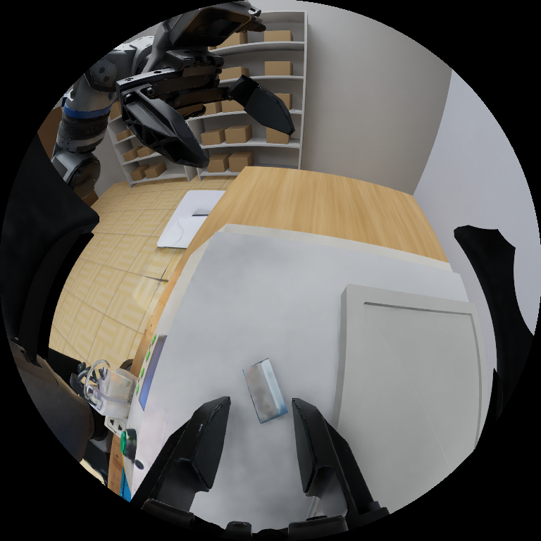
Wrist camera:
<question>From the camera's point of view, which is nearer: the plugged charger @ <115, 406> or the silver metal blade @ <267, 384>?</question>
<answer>The silver metal blade.</answer>
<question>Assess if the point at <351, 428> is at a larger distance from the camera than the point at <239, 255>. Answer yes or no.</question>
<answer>No.</answer>
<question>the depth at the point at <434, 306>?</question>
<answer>10 centimetres.</answer>
